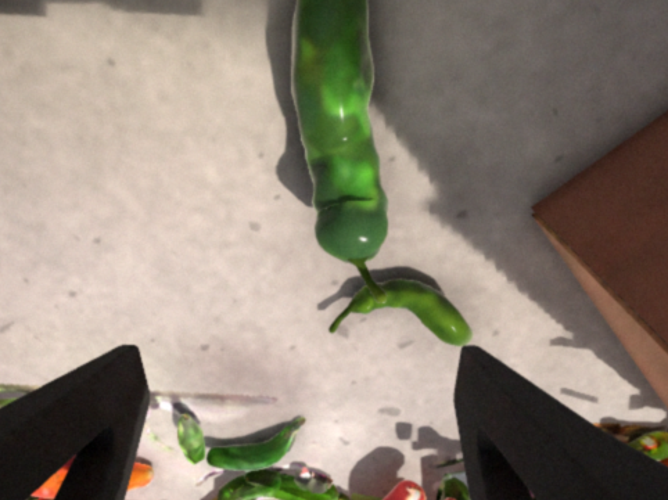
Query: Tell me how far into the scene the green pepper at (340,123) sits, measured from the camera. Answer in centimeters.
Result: Around 18.2 centimeters
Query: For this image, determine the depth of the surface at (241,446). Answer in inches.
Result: Around 12.3 inches
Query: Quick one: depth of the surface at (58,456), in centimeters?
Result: Around 6.3 centimeters
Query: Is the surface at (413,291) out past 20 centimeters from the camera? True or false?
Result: True
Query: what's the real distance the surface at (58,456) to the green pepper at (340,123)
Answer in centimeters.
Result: Around 14.7 centimeters
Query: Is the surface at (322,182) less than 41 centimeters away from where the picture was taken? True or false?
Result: True
